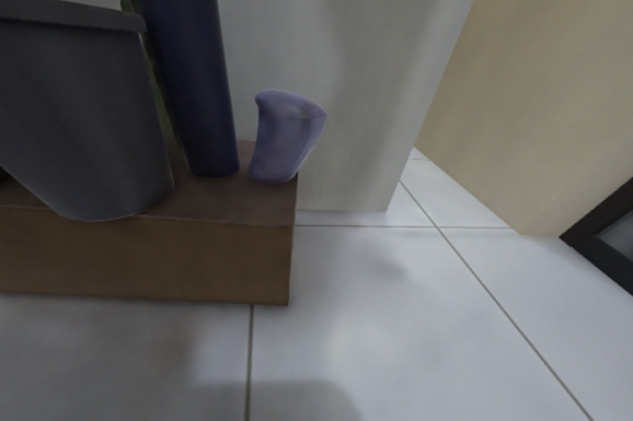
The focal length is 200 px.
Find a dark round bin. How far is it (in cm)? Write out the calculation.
Location: (81, 127)
Opposite edges: (66, 1), (66, 218)
Size in the image = 218 − 1 = 217 px
Physical size ≈ 16.9 cm
Distance = focal length × physical size ÷ size in the image = 200 × 16.9 ÷ 217 = 15.6 cm
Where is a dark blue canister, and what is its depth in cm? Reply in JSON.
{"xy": [209, 128], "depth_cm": 24.9}
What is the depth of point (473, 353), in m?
0.336
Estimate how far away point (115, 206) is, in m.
0.203
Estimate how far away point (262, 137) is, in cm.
26.9
